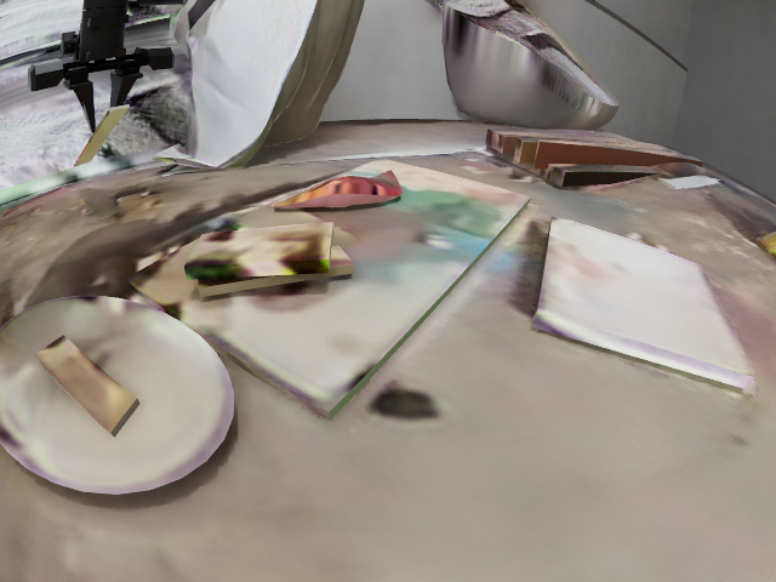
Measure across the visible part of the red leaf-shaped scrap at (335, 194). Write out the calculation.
True span ≈ 3.3 cm
Edges: (333, 178), (337, 207)
Apparent span = √((337 - 333)² + (207 - 178)²) = 29 px
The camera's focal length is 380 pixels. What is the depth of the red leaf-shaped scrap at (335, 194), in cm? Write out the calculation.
Depth = focal length · true span / apparent span = 380 · 3.3 / 29 = 43.2 cm
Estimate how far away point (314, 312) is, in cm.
26.5
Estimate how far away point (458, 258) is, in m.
0.345
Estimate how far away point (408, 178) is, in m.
0.528
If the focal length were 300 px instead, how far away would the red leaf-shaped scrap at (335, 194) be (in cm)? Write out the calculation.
Depth = focal length · true span / apparent span = 300 · 3.3 / 29 = 34.1 cm
